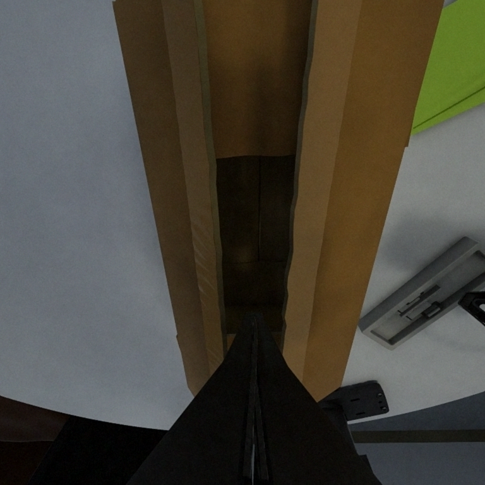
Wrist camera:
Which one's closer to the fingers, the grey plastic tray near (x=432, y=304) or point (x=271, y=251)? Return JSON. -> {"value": "point (x=271, y=251)"}
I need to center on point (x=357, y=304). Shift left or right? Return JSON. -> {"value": "right"}
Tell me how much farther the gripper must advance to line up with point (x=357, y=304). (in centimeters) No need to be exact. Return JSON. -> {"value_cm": 5}
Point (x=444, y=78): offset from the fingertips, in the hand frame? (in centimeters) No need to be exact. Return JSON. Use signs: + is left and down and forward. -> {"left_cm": -15, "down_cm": -11, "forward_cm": 16}
